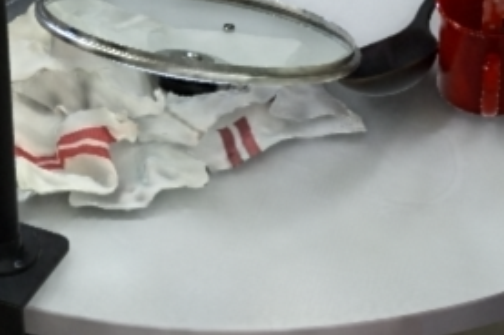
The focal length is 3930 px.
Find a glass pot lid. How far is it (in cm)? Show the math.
Location: (250, 51)
Edges: (38, 22), (359, 58)
Size in the image = sqrt((359 - 38)^2 + (58 - 22)^2) = 323 px
Real size ≈ 24.2 cm
Distance = focal length * real size / size in the image = 3930 * 24.2 / 323 = 294.4 cm
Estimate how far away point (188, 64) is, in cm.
285.0
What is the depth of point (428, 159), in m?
2.918
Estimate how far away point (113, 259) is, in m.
2.850
